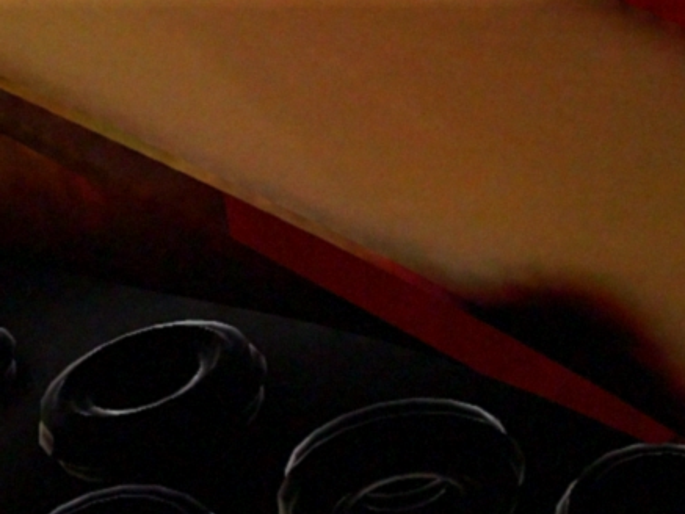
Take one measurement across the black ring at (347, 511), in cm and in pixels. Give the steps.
Actual size: about 5.1 cm
Edges: (279, 501), (525, 466)
Size in the image = sqrt((525 - 279)^2 + (501 - 466)^2) = 248 px
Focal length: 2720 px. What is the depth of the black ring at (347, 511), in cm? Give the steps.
Depth = focal length * actual size / size in the image = 2720 * 5.1 / 248 = 55.9 cm
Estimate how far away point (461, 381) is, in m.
0.632
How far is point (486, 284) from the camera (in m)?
0.657
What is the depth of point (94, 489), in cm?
61.0
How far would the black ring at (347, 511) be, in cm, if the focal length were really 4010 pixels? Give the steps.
Depth = focal length * actual size / size in the image = 4010 * 5.1 / 248 = 82.5 cm
